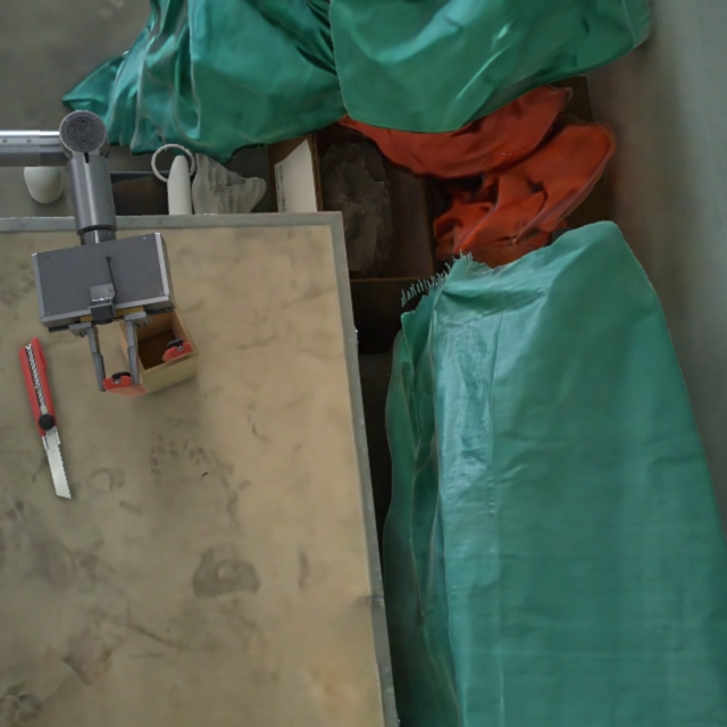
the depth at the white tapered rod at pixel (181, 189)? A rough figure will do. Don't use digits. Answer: seven feet
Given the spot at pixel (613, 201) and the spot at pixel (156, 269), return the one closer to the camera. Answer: the spot at pixel (156, 269)
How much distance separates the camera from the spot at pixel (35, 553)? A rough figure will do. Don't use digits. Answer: five feet
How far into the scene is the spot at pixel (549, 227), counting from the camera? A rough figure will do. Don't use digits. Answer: six feet
